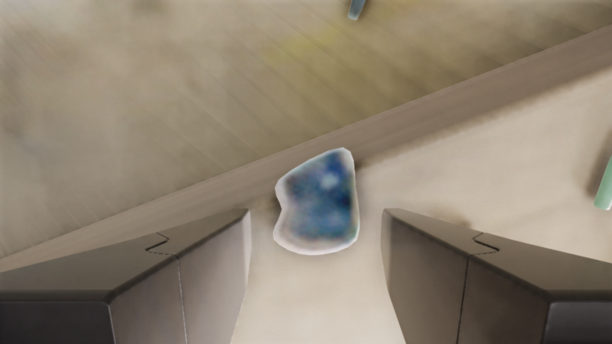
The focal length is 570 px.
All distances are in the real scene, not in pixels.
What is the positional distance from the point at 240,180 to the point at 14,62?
0.068 metres

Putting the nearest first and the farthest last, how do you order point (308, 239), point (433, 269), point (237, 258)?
1. point (433, 269)
2. point (237, 258)
3. point (308, 239)

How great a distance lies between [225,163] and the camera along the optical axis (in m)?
0.164

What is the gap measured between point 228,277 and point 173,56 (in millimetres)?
70

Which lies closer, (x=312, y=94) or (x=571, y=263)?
(x=571, y=263)

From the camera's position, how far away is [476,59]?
6.00 inches

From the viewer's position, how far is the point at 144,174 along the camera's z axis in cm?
16.5

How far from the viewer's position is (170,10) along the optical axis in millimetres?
146

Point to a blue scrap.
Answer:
(323, 223)

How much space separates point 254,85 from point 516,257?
3.76 inches

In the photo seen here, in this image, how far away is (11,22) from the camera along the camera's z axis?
146 mm

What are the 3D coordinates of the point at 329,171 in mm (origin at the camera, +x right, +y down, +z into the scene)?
(5, 0, 130)

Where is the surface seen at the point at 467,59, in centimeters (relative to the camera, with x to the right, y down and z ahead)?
(4.4, -3.0, 15.2)

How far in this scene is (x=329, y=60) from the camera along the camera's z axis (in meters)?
0.152

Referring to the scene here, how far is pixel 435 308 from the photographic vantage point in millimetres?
93

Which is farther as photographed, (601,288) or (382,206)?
(382,206)

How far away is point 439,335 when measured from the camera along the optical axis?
3.62 inches

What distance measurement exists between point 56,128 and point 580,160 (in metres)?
0.138
